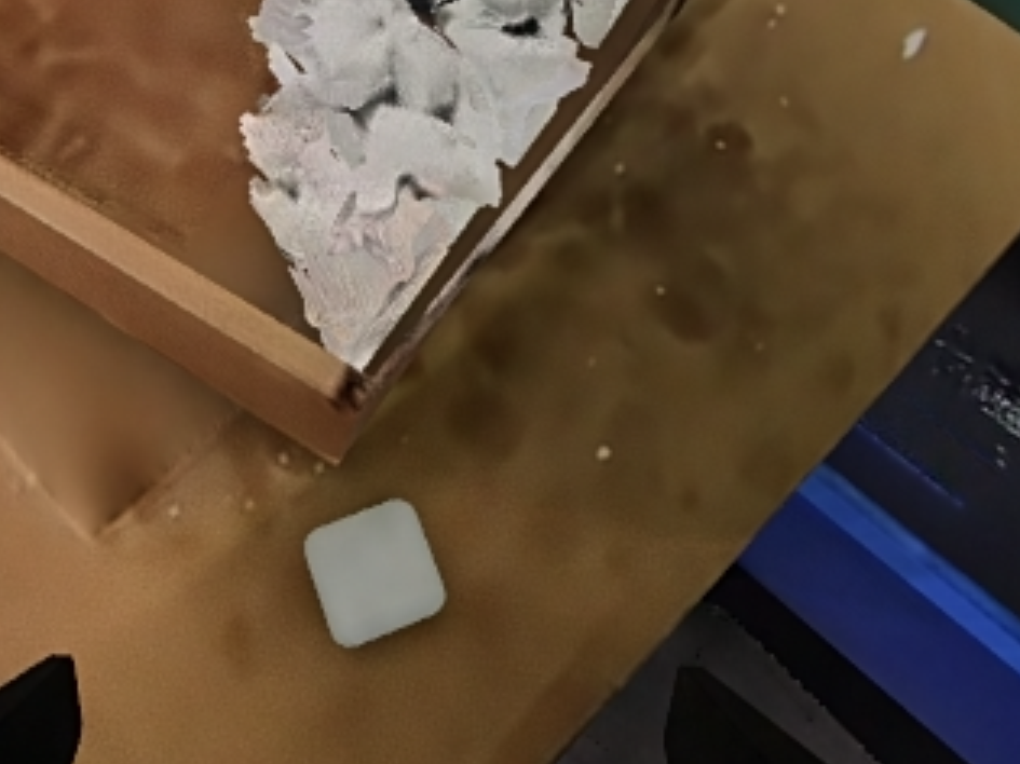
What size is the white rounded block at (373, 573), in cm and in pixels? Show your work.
Actual span ≈ 2.9 cm
Edge pixels: (352, 515), (394, 628)
Span in the image = √((394 − 352)² + (628 − 515)²) = 121 px
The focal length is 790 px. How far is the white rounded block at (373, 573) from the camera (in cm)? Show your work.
Depth = focal length × actual span / span in the image = 790 × 2.9 / 121 = 18.9 cm
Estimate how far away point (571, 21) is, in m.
0.273
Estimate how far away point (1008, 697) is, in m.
0.320
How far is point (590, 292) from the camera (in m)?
0.238
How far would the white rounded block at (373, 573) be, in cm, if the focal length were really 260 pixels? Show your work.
Depth = focal length × actual span / span in the image = 260 × 2.9 / 121 = 6.2 cm
